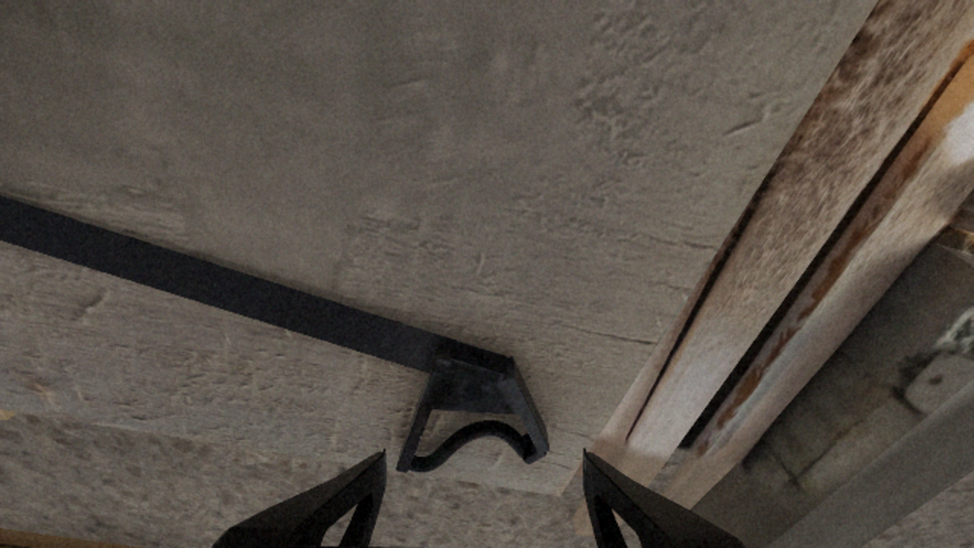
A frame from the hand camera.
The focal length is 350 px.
The left/right displacement of the long black bar at (70, 238) relative to the tool tip is 8.0 inches to the left.
The left-right offset of point (367, 324) with respect to the end effector is 2.5 inches to the left.
The left/right displacement of point (55, 218) relative to the tool tip is 8.1 inches to the left.
The distance separating point (478, 349) from the fingertips is 2.3 inches.
Looking down the gripper's axis, the fingertips are behind the long black bar at (70, 238) by 1.1 inches.
